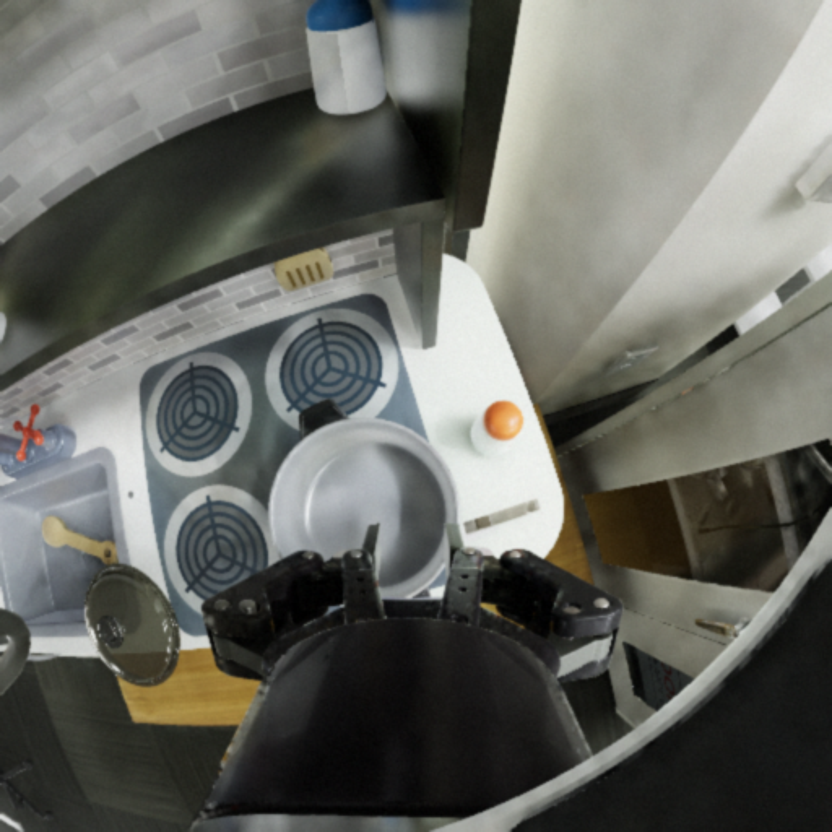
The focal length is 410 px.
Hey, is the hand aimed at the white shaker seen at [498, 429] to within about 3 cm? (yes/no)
no
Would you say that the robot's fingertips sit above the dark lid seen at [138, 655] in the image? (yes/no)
yes
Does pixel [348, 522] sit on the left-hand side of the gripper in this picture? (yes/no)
yes
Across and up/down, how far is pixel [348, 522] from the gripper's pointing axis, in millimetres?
left by 50 / down by 24
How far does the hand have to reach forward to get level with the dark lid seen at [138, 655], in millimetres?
32
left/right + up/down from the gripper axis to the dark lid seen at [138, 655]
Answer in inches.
left by 9.3 / down by 5.6
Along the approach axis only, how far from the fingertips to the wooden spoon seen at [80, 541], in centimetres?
13.7
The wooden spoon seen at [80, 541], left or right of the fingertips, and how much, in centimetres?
left by 39.8
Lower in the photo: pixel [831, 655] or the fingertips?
pixel [831, 655]
